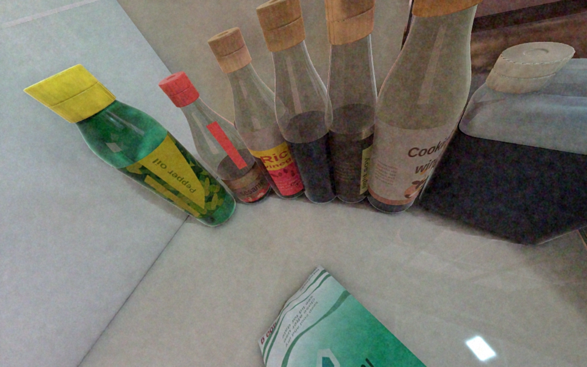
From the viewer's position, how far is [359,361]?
0.13 metres

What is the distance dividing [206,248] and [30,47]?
0.30m

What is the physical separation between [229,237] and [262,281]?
0.10 m

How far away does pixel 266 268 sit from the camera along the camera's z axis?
253 millimetres

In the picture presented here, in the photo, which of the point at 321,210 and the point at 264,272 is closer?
the point at 264,272

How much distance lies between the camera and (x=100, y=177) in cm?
23.5

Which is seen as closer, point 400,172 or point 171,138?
point 400,172

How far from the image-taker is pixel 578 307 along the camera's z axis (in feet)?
0.52

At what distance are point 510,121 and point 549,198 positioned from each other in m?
0.08

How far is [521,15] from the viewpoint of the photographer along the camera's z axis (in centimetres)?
14.5

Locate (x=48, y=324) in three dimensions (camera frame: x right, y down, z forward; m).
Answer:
(-0.303, 0.174, 0.213)

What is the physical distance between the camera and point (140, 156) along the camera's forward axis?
19.0 centimetres

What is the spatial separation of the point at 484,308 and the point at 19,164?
501mm

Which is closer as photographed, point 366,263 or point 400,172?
point 400,172

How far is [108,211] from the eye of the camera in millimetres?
248

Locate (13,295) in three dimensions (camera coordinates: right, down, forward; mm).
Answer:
(-306, 122, 188)

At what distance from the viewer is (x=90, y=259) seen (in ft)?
0.78
